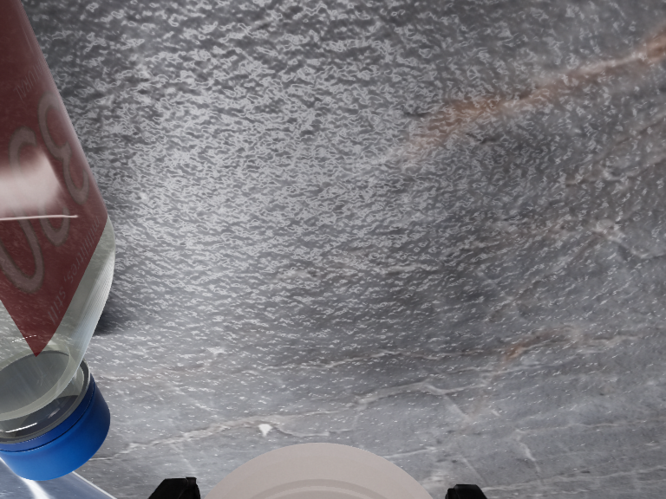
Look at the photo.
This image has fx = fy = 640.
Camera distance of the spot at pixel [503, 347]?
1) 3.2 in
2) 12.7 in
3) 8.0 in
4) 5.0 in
3
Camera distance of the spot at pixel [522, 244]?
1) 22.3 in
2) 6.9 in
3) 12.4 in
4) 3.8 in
2
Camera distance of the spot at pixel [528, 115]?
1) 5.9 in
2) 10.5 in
1
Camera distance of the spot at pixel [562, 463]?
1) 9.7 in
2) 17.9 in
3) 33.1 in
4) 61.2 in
1
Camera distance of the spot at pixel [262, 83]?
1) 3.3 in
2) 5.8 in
2
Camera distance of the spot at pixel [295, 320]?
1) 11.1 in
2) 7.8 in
2
